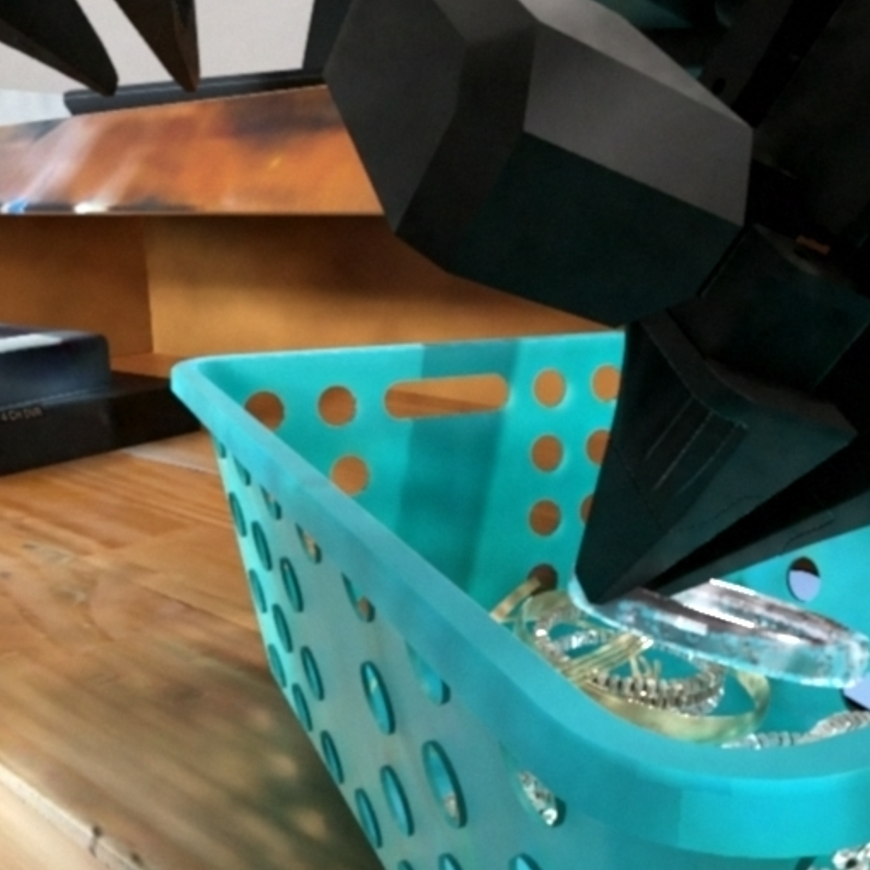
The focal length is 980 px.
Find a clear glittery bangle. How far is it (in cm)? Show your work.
Location: (809, 659)
Opposite edges: (568, 579), (869, 665)
Apparent span = sqrt((869 - 568)**2 + (665 - 579)**2) = 313 px
True span ~ 6.5 cm
Depth = focal length * true span / apparent span = 980 * 6.5 / 313 = 20.4 cm
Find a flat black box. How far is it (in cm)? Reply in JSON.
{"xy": [128, 405], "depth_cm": 70.0}
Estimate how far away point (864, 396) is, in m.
0.178
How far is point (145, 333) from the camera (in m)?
1.172
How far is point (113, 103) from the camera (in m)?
0.537
